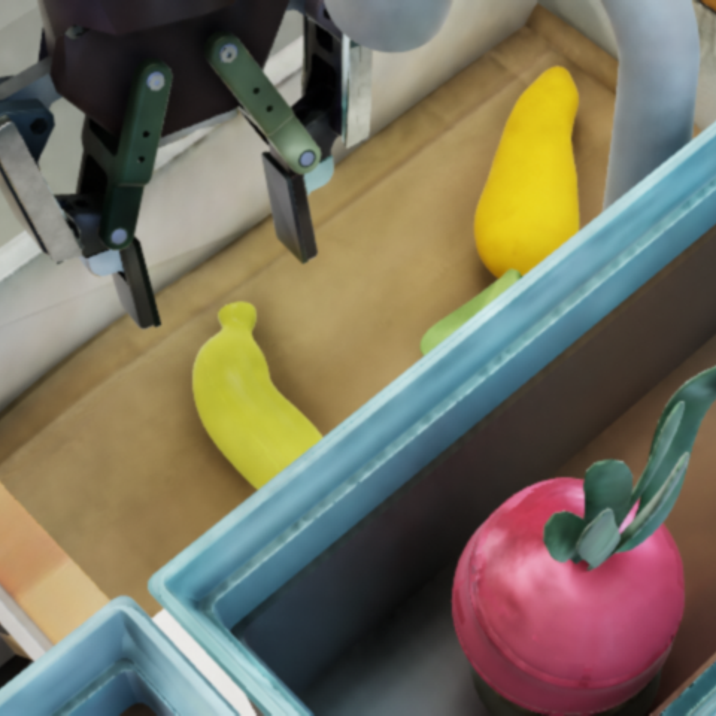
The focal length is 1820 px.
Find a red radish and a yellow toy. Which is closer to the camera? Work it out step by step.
Red radish: at (542, 566), depth ≈ 37.6 cm
Yellow toy: at (230, 367), depth ≈ 67.2 cm
Compare the depths: 37.6 < 67.2
Closer: red radish
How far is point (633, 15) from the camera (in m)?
0.42
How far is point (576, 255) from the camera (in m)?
0.42
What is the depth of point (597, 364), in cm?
44.2
